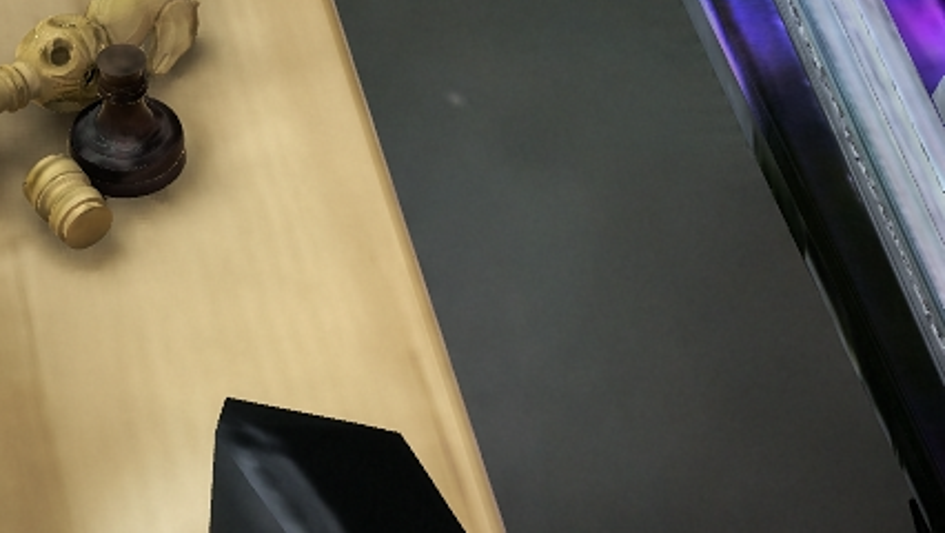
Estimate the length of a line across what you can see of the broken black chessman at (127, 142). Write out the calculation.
Real size ≈ 3.1 cm
Opposite edges: (97, 86), (154, 193)
Size in the image = sqrt((154 - 97)^2 + (193 - 86)^2) = 121 px
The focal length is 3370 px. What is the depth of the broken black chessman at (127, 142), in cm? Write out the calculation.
Depth = focal length * real size / size in the image = 3370 * 3.1 / 121 = 86.3 cm
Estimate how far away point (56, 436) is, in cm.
80.5
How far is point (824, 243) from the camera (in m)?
1.033
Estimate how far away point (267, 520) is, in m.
0.565
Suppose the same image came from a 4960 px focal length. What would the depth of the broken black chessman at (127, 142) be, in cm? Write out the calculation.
Depth = focal length * real size / size in the image = 4960 * 3.1 / 121 = 127.1 cm
